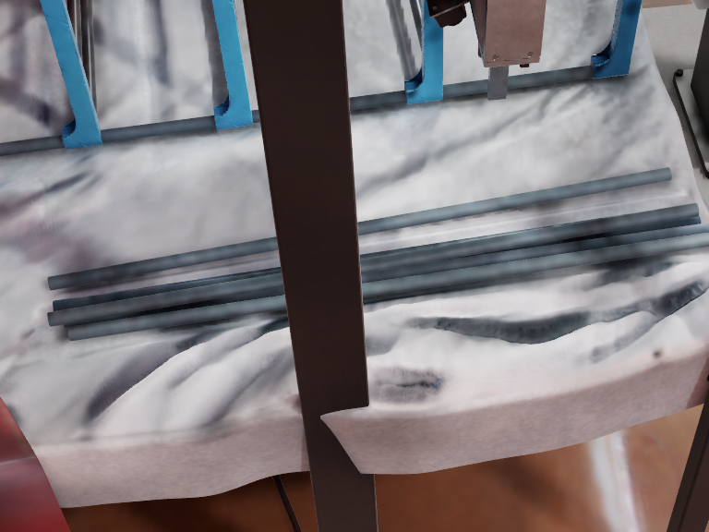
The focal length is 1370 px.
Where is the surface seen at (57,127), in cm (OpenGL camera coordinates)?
(-28.8, 13.4, -133.3)

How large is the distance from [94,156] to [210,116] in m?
0.117

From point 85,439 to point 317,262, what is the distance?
276 mm

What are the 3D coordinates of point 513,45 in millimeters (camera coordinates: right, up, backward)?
(120, 166, -1035)

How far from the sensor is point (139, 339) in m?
1.163

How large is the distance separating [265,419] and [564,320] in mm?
262

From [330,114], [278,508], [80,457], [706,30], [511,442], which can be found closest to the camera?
[330,114]

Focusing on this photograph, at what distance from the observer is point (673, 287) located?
1.168m

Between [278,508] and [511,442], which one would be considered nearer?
[511,442]

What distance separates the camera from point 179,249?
4.047ft

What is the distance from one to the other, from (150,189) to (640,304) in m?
0.459

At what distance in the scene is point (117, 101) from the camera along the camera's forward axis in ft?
4.436

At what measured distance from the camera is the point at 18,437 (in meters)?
1.064

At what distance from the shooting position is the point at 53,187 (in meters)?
1.285

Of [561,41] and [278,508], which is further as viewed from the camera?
[278,508]

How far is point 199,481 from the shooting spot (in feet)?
3.814

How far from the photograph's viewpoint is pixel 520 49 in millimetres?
1039
